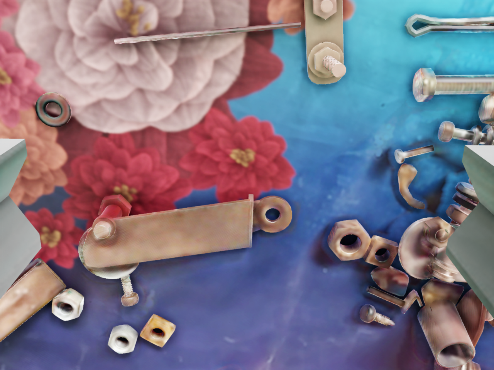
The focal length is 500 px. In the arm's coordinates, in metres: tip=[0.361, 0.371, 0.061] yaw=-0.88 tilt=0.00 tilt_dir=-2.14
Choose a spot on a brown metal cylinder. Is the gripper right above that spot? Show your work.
Brown metal cylinder: pixel (444, 333)
Going straight down, the gripper lands at: (247, 77)
Error right in the image ≈ 0.092 m
Error up in the image ≈ -0.111 m
Image right, in the arm's axes = (cos(yaw), sin(yaw)) = (cos(-0.88), sin(-0.88)) = (0.637, -0.771)
Image up, in the arm's axes = (-sin(yaw), cos(yaw)) = (0.771, 0.637)
Move = error right · image right + error up · image up = 0.092 · (0.637, -0.771) + (-0.111) · (0.771, 0.637) = (-0.027, -0.142) m
New position = tip + move = (0.361, 0.371) + (-0.027, -0.142) = (0.334, 0.229) m
Length of the move = √((-0.027)² + (-0.142)²) = 0.145 m
Lined up (within 0.02 m)? 0.145 ≥ 0.02, so no
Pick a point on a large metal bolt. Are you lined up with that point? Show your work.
Large metal bolt: pixel (465, 85)
Going straight down, the gripper lands at: (247, 77)
Error right in the image ≈ 0.088 m
Error up in the image ≈ 0.000 m
Image right, in the arm's axes = (cos(yaw), sin(yaw)) = (cos(-0.88), sin(-0.88)) = (0.637, -0.771)
Image up, in the arm's axes = (-sin(yaw), cos(yaw)) = (0.771, 0.637)
Move = error right · image right + error up · image up = 0.088 · (0.637, -0.771) + 0.000 · (0.771, 0.637) = (0.056, -0.068) m
New position = tip + move = (0.361, 0.371) + (0.056, -0.068) = (0.417, 0.303) m
Length of the move = √(0.056² + (-0.068)²) = 0.088 m
Lined up (within 0.02 m)? 0.088 ≥ 0.02, so no
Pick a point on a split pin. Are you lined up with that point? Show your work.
Split pin: pixel (478, 25)
Going straight down, the gripper lands at: (247, 77)
Error right in the image ≈ 0.092 m
Error up in the image ≈ 0.022 m
Image right, in the arm's axes = (cos(yaw), sin(yaw)) = (cos(-0.88), sin(-0.88)) = (0.637, -0.771)
Image up, in the arm's axes = (-sin(yaw), cos(yaw)) = (0.771, 0.637)
Move = error right · image right + error up · image up = 0.092 · (0.637, -0.771) + 0.022 · (0.771, 0.637) = (0.076, -0.057) m
New position = tip + move = (0.361, 0.371) + (0.076, -0.057) = (0.437, 0.314) m
Length of the move = √(0.076² + (-0.057)²) = 0.095 m
Lined up (within 0.02 m)? 0.095 ≥ 0.02, so no
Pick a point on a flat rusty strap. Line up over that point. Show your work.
Flat rusty strap: pixel (109, 247)
Going straight down, the gripper lands at: (247, 77)
Error right in the image ≈ -0.059 m
Error up in the image ≈ -0.071 m
Image right, in the arm's axes = (cos(yaw), sin(yaw)) = (cos(-0.88), sin(-0.88)) = (0.637, -0.771)
Image up, in the arm's axes = (-sin(yaw), cos(yaw)) = (0.771, 0.637)
Move = error right · image right + error up · image up = -0.059 · (0.637, -0.771) + (-0.071) · (0.771, 0.637) = (-0.092, 0.000) m
New position = tip + move = (0.361, 0.371) + (-0.092, 0.000) = (0.269, 0.371) m
Length of the move = √((-0.092)² + 0.000²) = 0.092 m
Already lined up (within 0.02 m)? 0.092 ≥ 0.02, so no
